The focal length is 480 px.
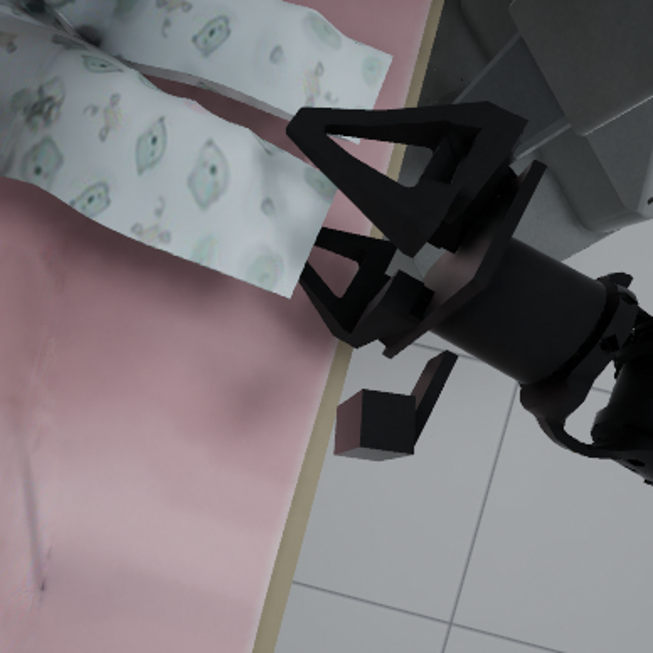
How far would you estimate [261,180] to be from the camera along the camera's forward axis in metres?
0.24

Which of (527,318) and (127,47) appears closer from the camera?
(527,318)

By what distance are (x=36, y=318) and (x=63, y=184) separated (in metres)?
0.13

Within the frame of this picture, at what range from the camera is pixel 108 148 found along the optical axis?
0.23 meters

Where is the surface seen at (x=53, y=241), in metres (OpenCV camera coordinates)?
(-0.204, -0.063, 0.321)

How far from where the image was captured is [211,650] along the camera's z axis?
0.34m

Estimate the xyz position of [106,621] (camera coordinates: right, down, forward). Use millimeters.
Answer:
(-167, 222, 325)

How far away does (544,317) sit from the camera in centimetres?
23.5

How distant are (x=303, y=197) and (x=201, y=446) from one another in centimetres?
19.1

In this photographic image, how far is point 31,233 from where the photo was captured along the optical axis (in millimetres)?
318

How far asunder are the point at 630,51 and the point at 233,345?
0.45 meters

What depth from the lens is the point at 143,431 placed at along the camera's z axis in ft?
1.09

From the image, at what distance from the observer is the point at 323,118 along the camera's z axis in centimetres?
21.3

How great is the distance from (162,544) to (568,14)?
2.003 ft

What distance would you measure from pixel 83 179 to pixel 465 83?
2.716 feet

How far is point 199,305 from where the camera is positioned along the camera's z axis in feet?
1.12

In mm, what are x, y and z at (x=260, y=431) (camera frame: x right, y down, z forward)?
(-55, 77, 348)

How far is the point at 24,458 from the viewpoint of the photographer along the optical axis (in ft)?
1.03

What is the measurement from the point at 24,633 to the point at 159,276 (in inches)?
11.33
